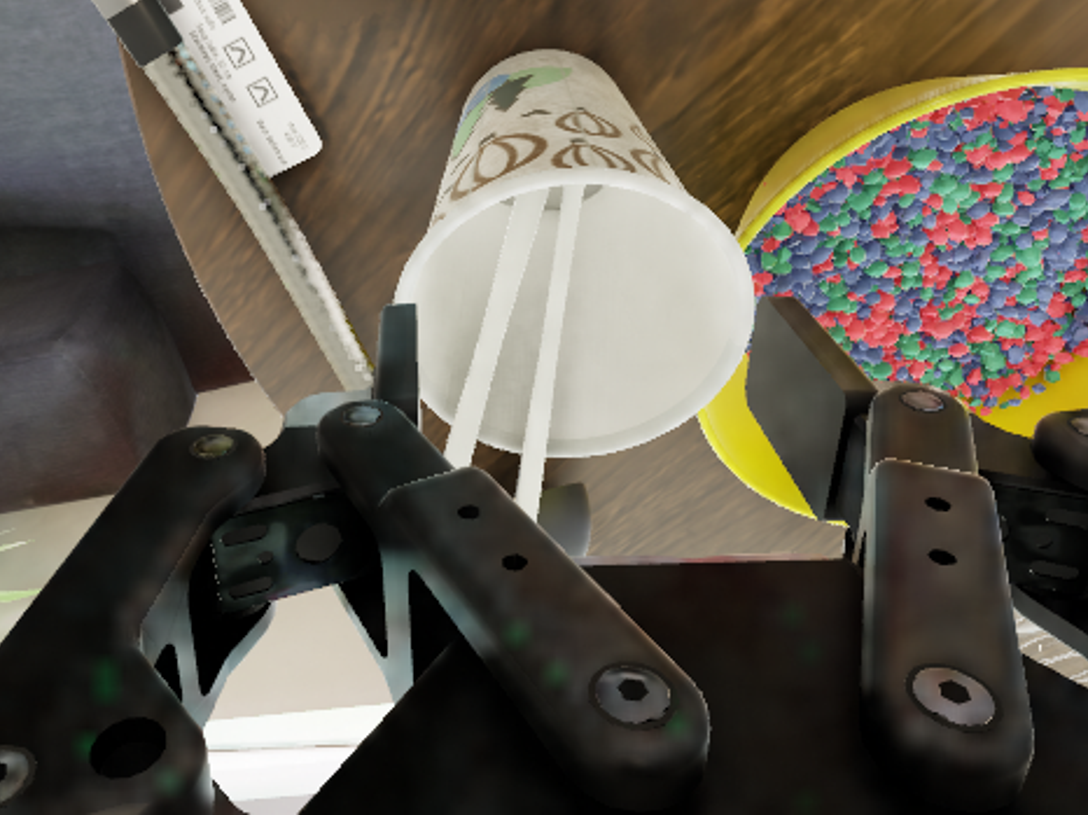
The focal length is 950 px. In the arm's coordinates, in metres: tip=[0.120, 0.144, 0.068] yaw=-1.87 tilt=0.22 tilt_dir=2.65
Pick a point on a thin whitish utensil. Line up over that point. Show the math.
Thin whitish utensil: at (538, 414)
Spot straight below the gripper: (549, 129)
Offset right in the picture: about -0.001 m
Offset up in the picture: about -0.064 m
Picture right, in the arm's axes = (cos(yaw), sin(yaw)) = (cos(-1.87), sin(-1.87)) = (-0.295, -0.956)
Picture up, in the arm's axes = (-sin(yaw), cos(yaw)) = (0.956, -0.295)
Move = offset right * picture right + offset up * picture up = -0.001 * (-0.295, -0.956) + (-0.064) * (0.956, -0.295) = (-0.061, 0.020) m
Target = tip + move = (0.120, 0.144) + (-0.061, 0.020) = (0.059, 0.164) m
Distance to move = sqrt((-0.061)^2 + 0.020^2) = 0.064 m
Lined up before the move (within 0.02 m)? 0.064 >= 0.02, so no
